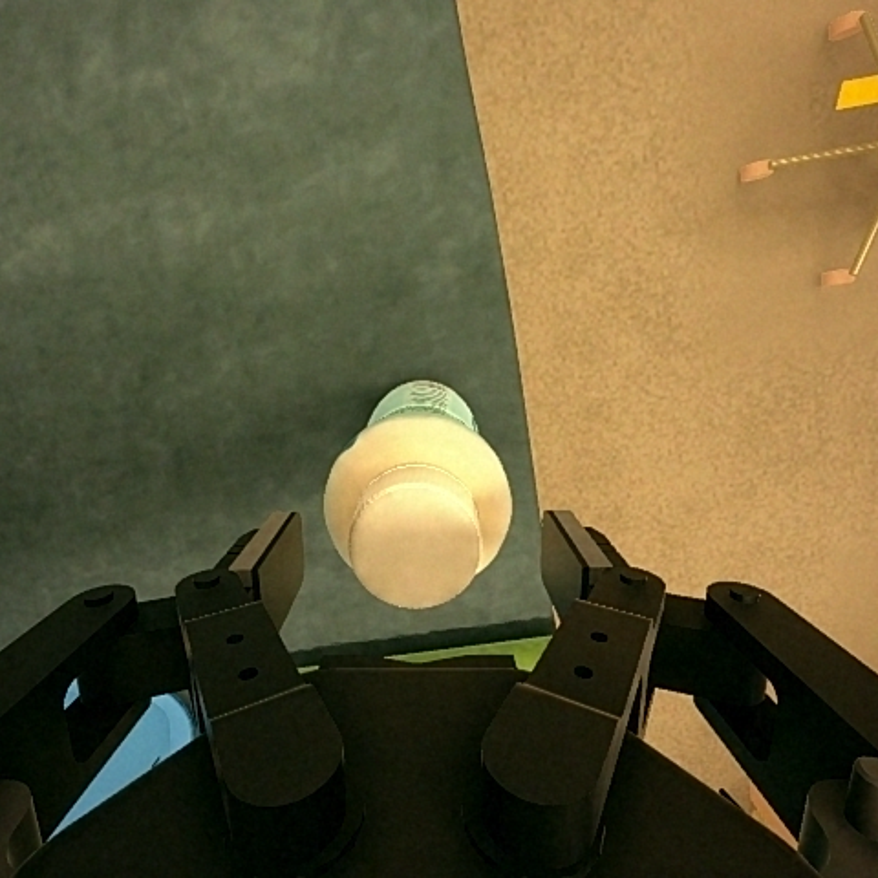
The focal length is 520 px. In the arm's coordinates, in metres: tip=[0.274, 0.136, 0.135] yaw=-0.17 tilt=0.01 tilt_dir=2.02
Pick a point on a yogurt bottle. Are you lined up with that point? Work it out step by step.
Yogurt bottle: pixel (417, 414)
Where the gripper would land: (426, 427)
Offset right in the image ≈ -0.001 m
Offset up in the image ≈ 0.031 m
Image right, in the arm's axes = (cos(yaw), sin(yaw)) = (cos(-0.17), sin(-0.17)) = (0.986, -0.169)
Image up, in the arm's axes = (-sin(yaw), cos(yaw)) = (0.169, 0.986)
Move = offset right * image right + offset up * image up = -0.001 * (0.986, -0.169) + 0.031 * (0.169, 0.986) = (0.004, 0.031) m
Target = tip + move = (0.274, 0.136) + (0.004, 0.031) = (0.278, 0.167) m
Distance to move = sqrt(0.004^2 + 0.031^2) = 0.031 m
Lined up (within 0.02 m)? 0.031 >= 0.02, so no
